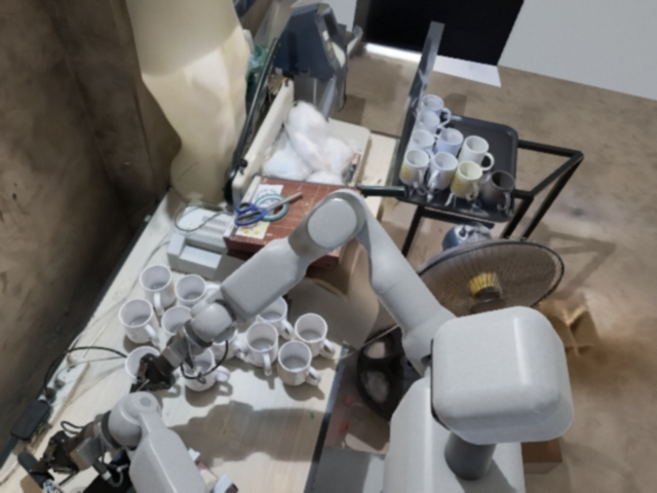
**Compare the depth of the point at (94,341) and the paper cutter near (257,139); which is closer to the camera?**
The point at (94,341).

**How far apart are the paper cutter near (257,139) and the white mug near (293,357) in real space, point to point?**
Around 0.68 meters.

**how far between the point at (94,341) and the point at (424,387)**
Around 0.91 meters.

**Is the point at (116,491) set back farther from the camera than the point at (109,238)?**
No.

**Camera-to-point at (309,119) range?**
Around 1.74 meters.

